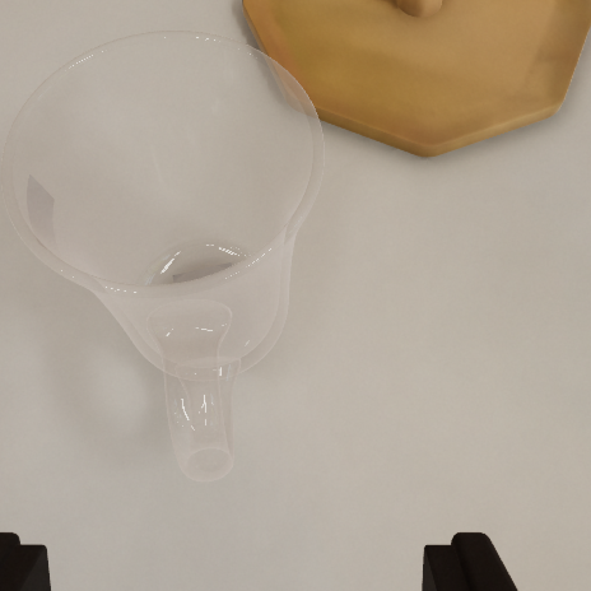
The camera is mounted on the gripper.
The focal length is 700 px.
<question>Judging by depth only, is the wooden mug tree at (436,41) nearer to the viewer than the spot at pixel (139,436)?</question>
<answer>No.</answer>
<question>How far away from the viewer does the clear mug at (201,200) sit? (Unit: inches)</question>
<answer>9.8 inches.</answer>
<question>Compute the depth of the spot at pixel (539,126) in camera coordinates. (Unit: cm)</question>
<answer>30.8 centimeters.</answer>
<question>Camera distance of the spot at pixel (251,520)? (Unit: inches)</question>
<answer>9.4 inches.</answer>
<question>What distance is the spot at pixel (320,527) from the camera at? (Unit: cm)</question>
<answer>23.9 centimeters.</answer>
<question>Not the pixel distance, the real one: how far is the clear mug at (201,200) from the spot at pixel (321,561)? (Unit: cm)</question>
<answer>12.9 centimeters.</answer>
